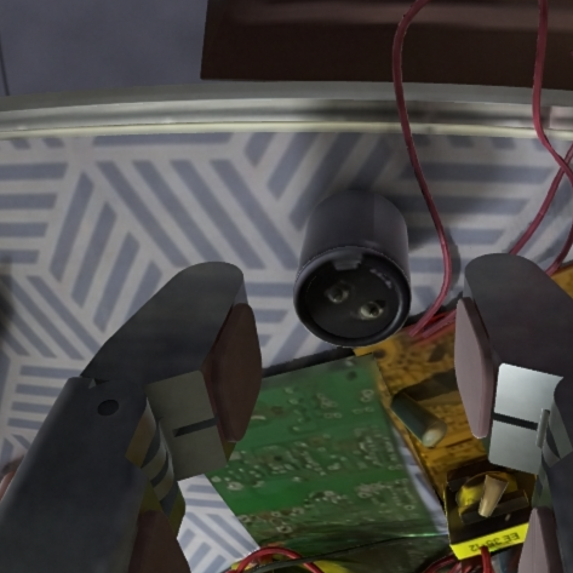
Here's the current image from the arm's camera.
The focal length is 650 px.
Planning a pinch grasp on the large black capacitor at 357,282: how wide is it? Reply in plain English.
=> The true width of the large black capacitor at 357,282 is 3.2 cm.
Estimate the camera's range to the large black capacitor at 357,282. Reply in plain English.
=> The distance from the camera to the large black capacitor at 357,282 is 17.9 cm.
Please tell me how long the large black capacitor at 357,282 is. Reply in plain English.
=> At full length, the large black capacitor at 357,282 measures close to 4.9 cm.
